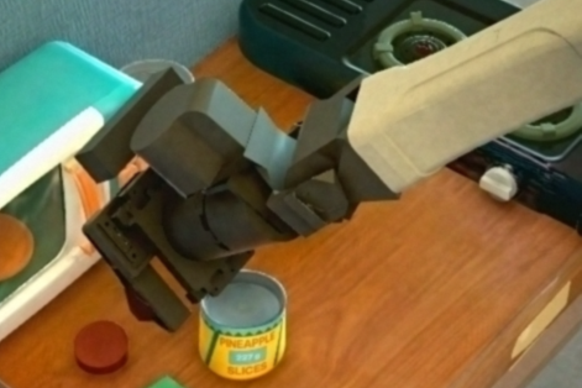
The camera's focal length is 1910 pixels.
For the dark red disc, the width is 0.04 m.
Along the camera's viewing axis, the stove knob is 1.55 m out.
